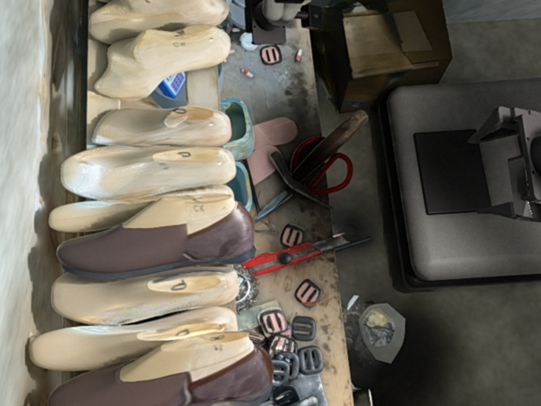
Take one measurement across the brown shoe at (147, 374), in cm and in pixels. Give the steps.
Physical size ≈ 26.5 cm
Edge pixels: (70, 379), (273, 368)
Apparent size = √((273 - 70)² + (379 - 368)²) = 203 px
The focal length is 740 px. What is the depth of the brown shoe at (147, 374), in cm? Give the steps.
Depth = focal length · physical size / apparent size = 740 · 26.5 / 203 = 96.6 cm
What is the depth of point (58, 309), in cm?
101.3
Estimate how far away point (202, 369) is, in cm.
92.9
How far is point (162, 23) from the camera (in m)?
1.16
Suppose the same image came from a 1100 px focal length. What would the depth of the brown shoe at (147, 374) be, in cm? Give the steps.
Depth = focal length · physical size / apparent size = 1100 · 26.5 / 203 = 143.6 cm
